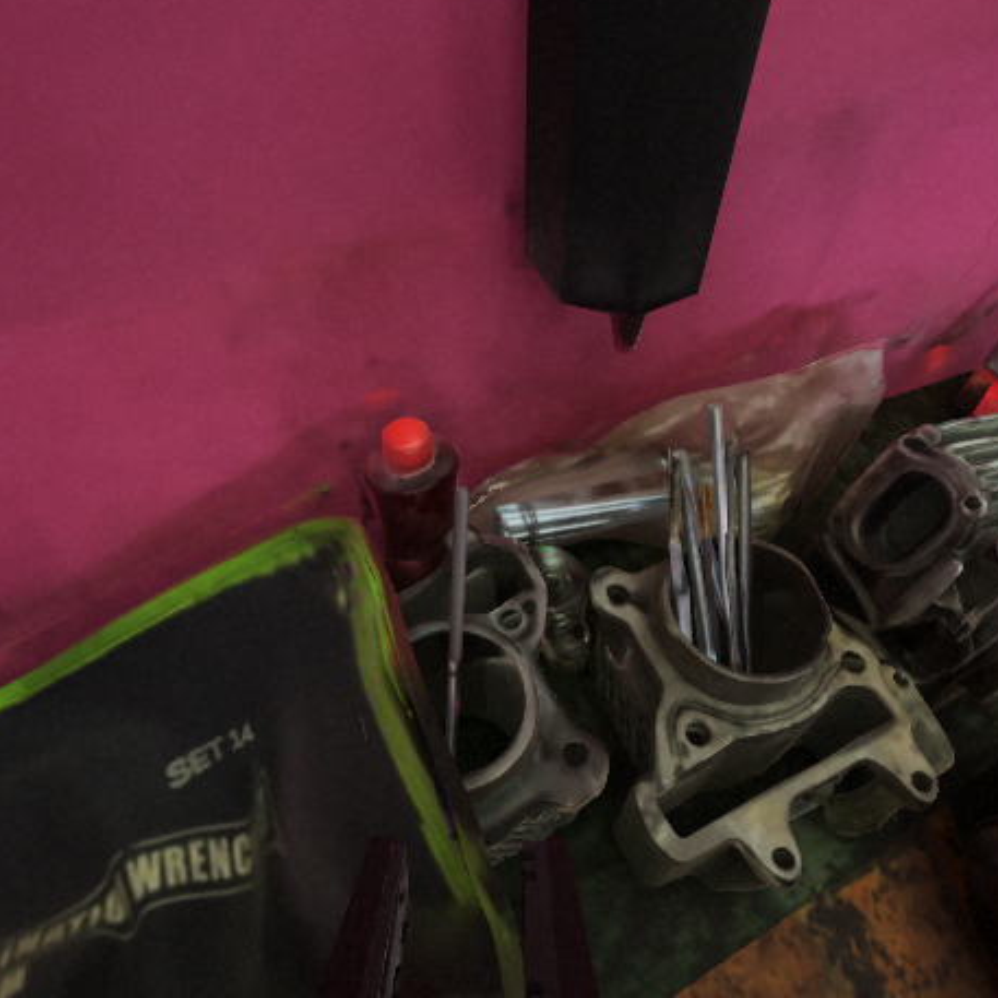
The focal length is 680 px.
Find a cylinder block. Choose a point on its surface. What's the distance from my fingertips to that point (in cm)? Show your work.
Where the fingertips would meet: pixel (469, 879), depth ≈ 11.3 cm
Cylinder block: pixel (686, 697), depth ≈ 26.0 cm
Ahead = object depth − fingertip depth = 26.0 − 11.3 = 14.7 cm
Right of the fingertips ≈ 7.6 cm
Down from the fingertips ≈ 1.8 cm
Straight-line distance = √(ahead² + right² + down²) = √(14.7² + 7.6² + 1.8²) = 16.6 cm
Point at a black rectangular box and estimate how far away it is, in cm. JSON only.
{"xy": [643, 123], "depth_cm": 18.2}
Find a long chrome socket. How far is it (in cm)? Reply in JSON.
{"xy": [638, 492], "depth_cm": 34.0}
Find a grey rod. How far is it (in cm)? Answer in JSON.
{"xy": [461, 553], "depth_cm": 23.0}
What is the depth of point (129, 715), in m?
0.286
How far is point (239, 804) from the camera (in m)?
0.277
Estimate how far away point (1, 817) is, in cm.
26.4
